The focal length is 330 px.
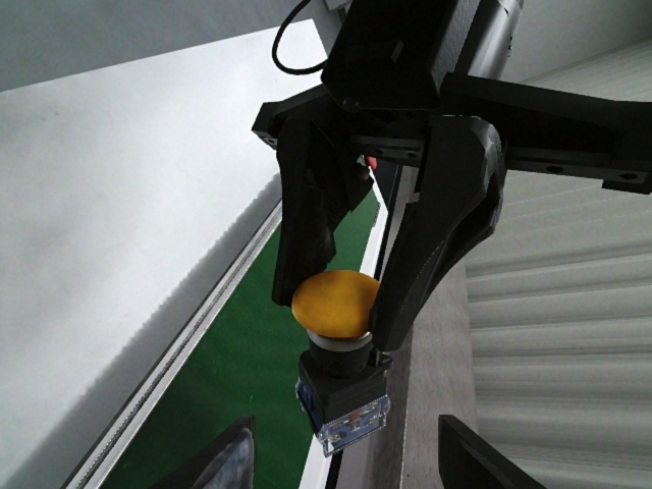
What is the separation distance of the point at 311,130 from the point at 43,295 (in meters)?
0.184

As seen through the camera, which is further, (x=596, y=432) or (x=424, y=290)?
(x=596, y=432)

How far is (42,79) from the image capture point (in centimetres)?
88.1

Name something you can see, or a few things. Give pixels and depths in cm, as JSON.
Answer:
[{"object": "conveyor", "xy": [93, 464], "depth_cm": 14.8}]

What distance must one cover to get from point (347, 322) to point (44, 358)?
0.184m

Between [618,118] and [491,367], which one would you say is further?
[491,367]

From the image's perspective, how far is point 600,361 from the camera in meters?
0.961

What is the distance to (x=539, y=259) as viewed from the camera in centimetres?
138.9

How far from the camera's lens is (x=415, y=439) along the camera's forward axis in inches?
16.63

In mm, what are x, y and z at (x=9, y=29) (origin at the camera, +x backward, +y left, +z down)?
(-838, 805, -549)

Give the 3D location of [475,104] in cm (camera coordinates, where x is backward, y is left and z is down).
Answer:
(-10.2, -4.6, -4.3)

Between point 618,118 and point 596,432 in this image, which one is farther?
point 596,432

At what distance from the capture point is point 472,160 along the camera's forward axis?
0.299ft

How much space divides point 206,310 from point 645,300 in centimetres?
140.0

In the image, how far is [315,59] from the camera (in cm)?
62.2

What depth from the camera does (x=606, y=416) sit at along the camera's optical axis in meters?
0.838

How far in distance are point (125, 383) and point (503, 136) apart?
0.839ft

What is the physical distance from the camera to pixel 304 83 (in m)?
0.557
